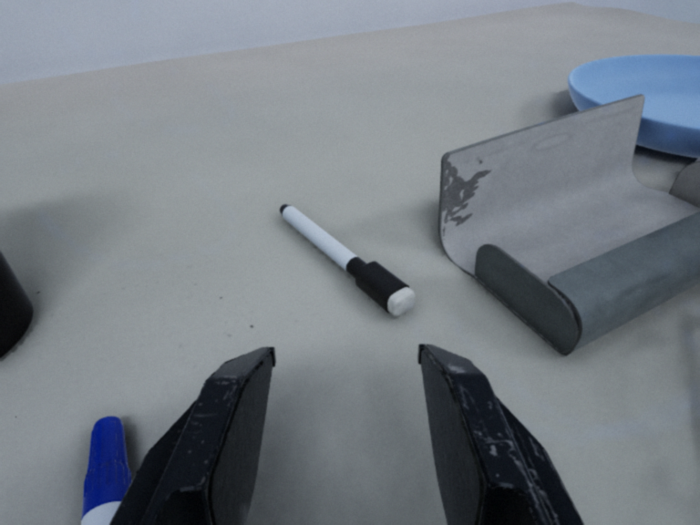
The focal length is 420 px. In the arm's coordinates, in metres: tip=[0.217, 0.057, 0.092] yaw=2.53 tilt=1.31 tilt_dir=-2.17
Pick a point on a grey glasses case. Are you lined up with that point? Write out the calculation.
Grey glasses case: at (571, 282)
Spot straight below the gripper: (353, 442)
Gap right in the image ≈ 0.085 m
Gap up in the image ≈ 0.048 m
Image right, in the arm's axes = (cos(yaw), sin(yaw)) = (cos(2.53), sin(2.53)) = (-0.819, 0.574)
Image up, in the arm's axes = (-sin(yaw), cos(yaw)) = (-0.574, -0.819)
Move = gap right * image right + gap up * image up = 0.085 * (-0.819, 0.574) + 0.048 * (-0.574, -0.819) = (-0.097, 0.009) m
New position = tip + move = (0.217, 0.057) + (-0.097, 0.009) = (0.120, 0.066) m
Length of the move = sqrt((-0.097)^2 + 0.009^2) = 0.097 m
Lined up (within 0.02 m)? 0.097 >= 0.02, so no
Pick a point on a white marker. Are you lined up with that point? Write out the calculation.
White marker: at (376, 283)
Spot straight below the gripper: (353, 442)
Gap right in the image ≈ 0.011 m
Gap up in the image ≈ 0.068 m
Image right, in the arm's axes = (cos(yaw), sin(yaw)) = (cos(2.53), sin(2.53)) = (-0.819, 0.574)
Image up, in the arm's axes = (-sin(yaw), cos(yaw)) = (-0.574, -0.819)
Move = gap right * image right + gap up * image up = 0.011 * (-0.819, 0.574) + 0.068 * (-0.574, -0.819) = (-0.048, -0.049) m
New position = tip + move = (0.217, 0.057) + (-0.048, -0.049) = (0.169, 0.008) m
Length of the move = sqrt((-0.048)^2 + (-0.049)^2) = 0.069 m
Lined up (within 0.02 m)? 0.069 >= 0.02, so no
